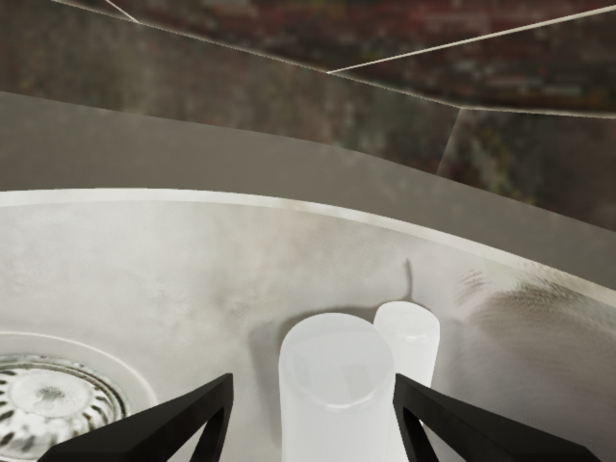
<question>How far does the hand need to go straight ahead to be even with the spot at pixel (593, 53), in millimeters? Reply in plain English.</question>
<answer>Still 95 millimetres.</answer>
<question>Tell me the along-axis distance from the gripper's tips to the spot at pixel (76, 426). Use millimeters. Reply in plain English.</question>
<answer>Approximately 37 millimetres.</answer>
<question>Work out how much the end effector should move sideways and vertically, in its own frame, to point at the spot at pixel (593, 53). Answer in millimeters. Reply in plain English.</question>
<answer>The in-plane displacement from the gripper axis to the spot at pixel (593, 53) amounts to 199 millimetres to the right and 186 millimetres up.</answer>
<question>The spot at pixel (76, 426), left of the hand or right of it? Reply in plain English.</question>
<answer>Looks like left.</answer>
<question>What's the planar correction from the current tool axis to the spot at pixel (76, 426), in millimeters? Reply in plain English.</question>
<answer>The gripper should go 143 millimetres to the left and 53 millimetres down.</answer>
